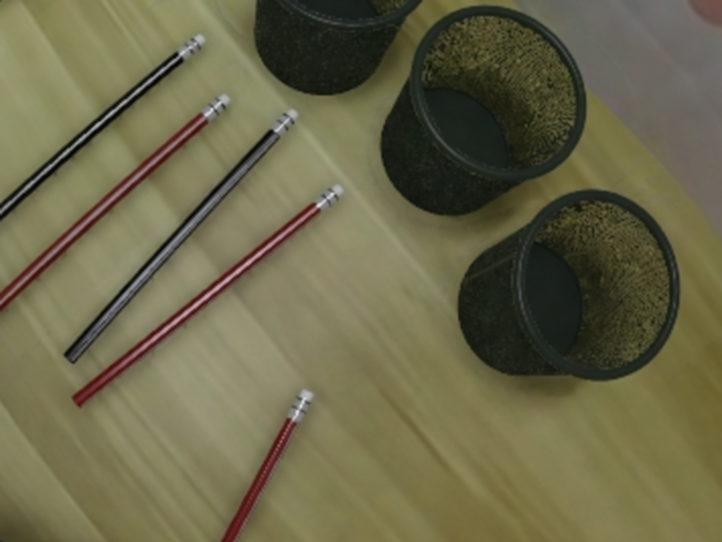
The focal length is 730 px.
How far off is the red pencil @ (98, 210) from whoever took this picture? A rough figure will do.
37 centimeters.
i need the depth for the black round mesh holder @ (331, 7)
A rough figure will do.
41 centimeters.
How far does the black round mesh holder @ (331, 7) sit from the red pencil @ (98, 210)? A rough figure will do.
18 centimeters.
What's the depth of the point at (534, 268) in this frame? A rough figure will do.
41 centimeters.
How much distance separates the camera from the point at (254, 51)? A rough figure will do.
40 centimeters.
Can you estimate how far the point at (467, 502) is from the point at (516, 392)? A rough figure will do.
7 centimeters.
